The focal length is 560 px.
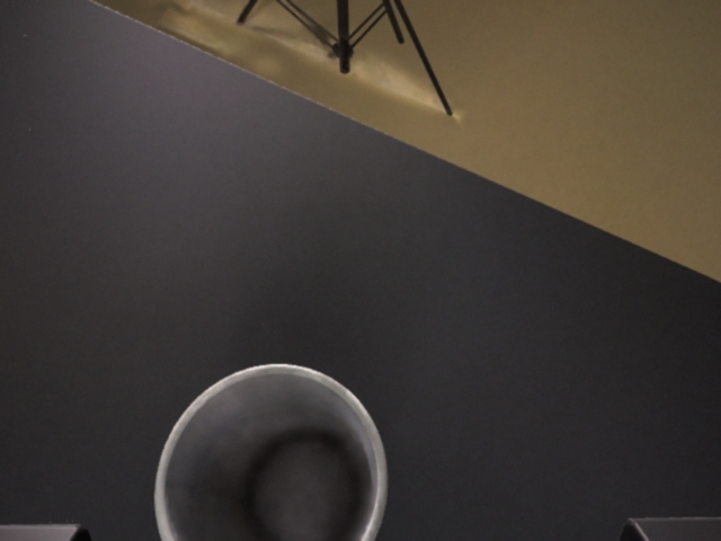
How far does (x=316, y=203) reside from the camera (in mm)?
392

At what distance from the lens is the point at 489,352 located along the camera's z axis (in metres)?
0.350

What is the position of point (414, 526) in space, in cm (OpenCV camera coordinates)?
(3.0, 14.2, 31.1)

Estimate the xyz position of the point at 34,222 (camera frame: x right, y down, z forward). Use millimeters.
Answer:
(-224, -33, 386)

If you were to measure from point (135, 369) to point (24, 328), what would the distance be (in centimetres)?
7.9

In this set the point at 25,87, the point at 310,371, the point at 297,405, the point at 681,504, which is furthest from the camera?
the point at 25,87

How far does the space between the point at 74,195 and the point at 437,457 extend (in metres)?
0.302

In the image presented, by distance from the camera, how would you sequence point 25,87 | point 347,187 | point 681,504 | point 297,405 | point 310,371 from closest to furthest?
1. point 310,371
2. point 297,405
3. point 681,504
4. point 347,187
5. point 25,87

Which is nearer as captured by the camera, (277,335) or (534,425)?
(534,425)

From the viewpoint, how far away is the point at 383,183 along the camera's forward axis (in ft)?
1.308

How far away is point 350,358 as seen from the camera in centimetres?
34.9

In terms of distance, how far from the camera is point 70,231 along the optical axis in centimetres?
38.4

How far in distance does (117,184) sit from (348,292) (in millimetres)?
184

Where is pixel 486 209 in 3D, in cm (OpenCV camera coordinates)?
(8.7, -4.3, 39.0)

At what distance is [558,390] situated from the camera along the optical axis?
0.341 metres

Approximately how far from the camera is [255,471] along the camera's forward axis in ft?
1.034

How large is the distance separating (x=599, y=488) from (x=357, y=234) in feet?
0.696

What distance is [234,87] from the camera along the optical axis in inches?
17.03

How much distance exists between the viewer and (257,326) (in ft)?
1.171

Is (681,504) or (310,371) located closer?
(310,371)

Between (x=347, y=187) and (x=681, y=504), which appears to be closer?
(x=681, y=504)

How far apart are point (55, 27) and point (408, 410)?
41.3cm

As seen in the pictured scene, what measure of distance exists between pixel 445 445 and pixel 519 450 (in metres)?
0.043
